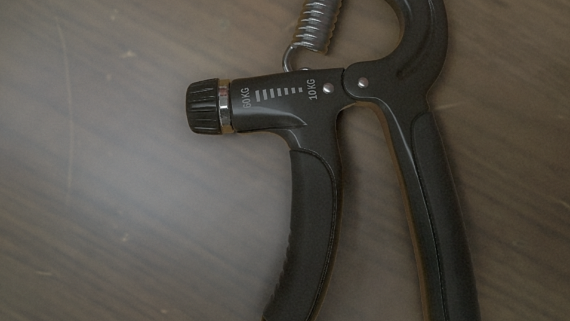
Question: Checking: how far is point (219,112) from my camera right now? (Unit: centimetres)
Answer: 20.9 centimetres.

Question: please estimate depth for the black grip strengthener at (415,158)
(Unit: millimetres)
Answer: 210 millimetres.

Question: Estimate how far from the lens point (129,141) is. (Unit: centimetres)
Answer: 23.1 centimetres.

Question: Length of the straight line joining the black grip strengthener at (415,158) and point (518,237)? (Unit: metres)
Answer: 0.061 metres.

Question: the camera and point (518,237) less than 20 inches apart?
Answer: Yes.

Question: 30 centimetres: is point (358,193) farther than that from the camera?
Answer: No.

